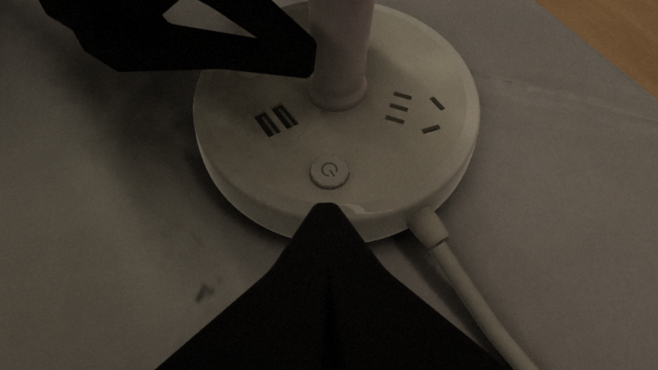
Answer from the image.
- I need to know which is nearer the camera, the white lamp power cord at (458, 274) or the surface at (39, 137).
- The white lamp power cord at (458, 274).
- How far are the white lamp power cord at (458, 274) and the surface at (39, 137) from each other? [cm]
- 19.4cm.
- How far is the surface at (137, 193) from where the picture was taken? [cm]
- 21.1cm.
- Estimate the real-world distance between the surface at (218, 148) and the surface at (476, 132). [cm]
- 10.0cm.
